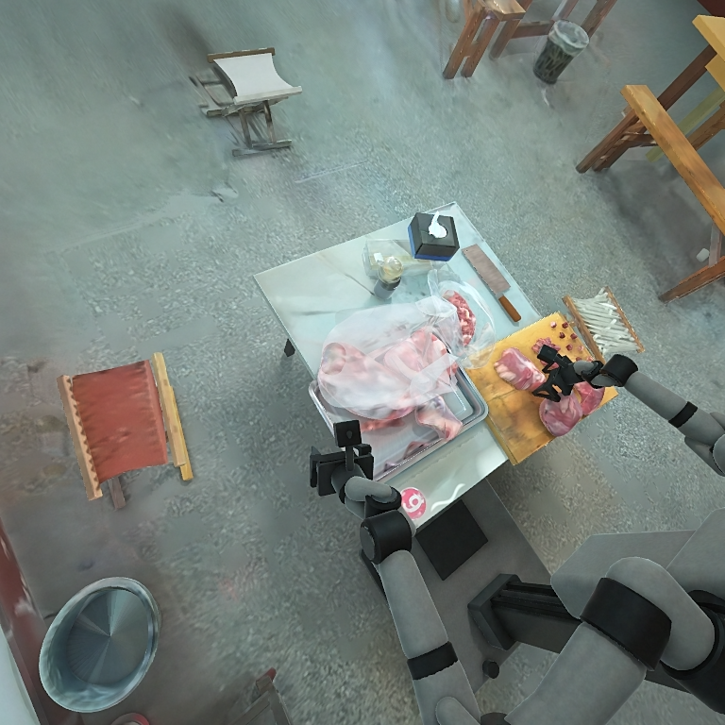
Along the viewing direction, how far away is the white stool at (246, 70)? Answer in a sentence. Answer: It's about 1.77 m away.
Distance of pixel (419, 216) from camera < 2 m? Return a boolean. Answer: True
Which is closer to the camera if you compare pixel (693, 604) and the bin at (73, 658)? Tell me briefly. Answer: pixel (693, 604)
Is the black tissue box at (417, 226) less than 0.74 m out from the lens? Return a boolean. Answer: False
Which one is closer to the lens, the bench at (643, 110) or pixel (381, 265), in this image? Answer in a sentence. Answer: Pixel (381, 265) is closer.
